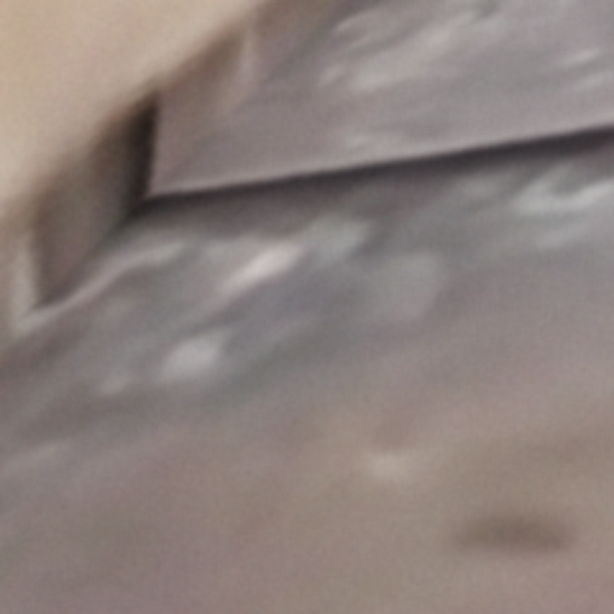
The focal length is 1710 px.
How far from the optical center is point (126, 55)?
209 mm

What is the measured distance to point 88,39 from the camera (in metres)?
0.204

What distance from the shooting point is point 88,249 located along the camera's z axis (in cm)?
20.1

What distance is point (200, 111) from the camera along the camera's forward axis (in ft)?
0.720

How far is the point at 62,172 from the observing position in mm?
199

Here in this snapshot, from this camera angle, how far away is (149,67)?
21.2 centimetres
